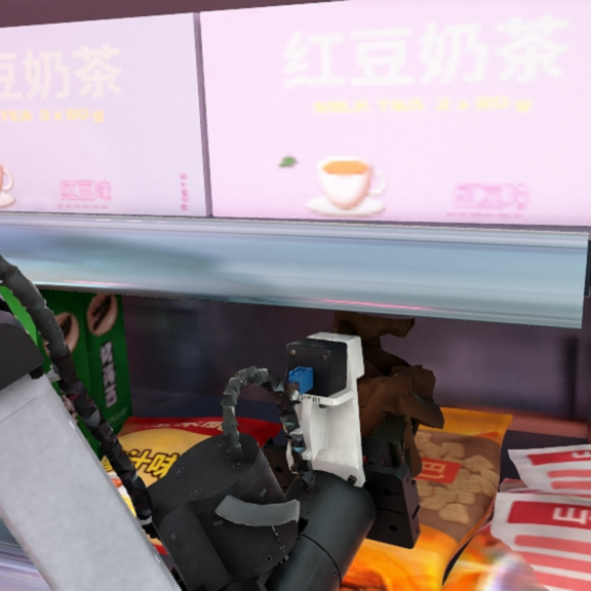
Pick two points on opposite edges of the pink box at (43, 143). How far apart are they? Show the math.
Physical span ≈ 13.5 cm
Edge pixels: (34, 24), (49, 212)
Apparent span = √((49 - 34)² + (212 - 24)²) = 189 px
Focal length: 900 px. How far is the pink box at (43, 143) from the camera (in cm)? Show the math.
Distance from the camera = focal length · physical span / apparent span = 900 · 13.5 / 189 = 64.3 cm
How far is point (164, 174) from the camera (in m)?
0.631
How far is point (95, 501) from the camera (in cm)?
44.2
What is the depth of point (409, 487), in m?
0.557
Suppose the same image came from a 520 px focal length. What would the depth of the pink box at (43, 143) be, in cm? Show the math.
Distance from the camera = focal length · physical span / apparent span = 520 · 13.5 / 189 = 37.1 cm
